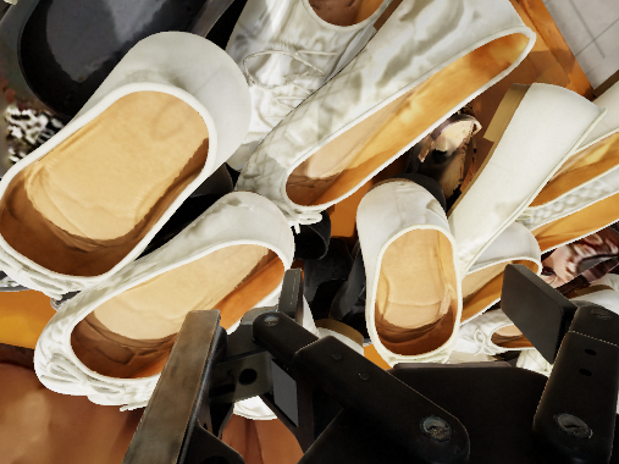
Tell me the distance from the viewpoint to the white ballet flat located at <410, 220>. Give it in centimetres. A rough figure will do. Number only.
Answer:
23
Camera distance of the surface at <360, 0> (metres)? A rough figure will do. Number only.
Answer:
0.24
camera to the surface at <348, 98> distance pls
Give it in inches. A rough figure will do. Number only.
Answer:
9
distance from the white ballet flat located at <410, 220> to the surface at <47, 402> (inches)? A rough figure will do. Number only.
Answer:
22
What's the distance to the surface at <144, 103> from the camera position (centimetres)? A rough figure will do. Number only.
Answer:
18
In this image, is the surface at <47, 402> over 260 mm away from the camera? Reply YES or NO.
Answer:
YES
